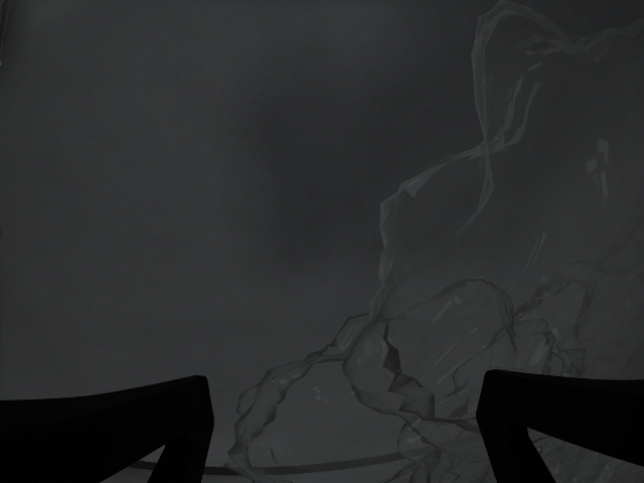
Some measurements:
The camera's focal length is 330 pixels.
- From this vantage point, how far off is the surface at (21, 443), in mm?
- Its depth is about 18 mm.
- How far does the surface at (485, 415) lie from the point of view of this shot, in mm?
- I'd estimate 64 mm.
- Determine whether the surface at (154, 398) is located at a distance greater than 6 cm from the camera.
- Nope
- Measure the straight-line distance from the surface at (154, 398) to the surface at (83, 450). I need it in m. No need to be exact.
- The distance is about 0.02 m.
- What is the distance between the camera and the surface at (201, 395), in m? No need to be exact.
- It's roughly 0.06 m from the lens.
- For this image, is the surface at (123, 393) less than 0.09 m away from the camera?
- Yep
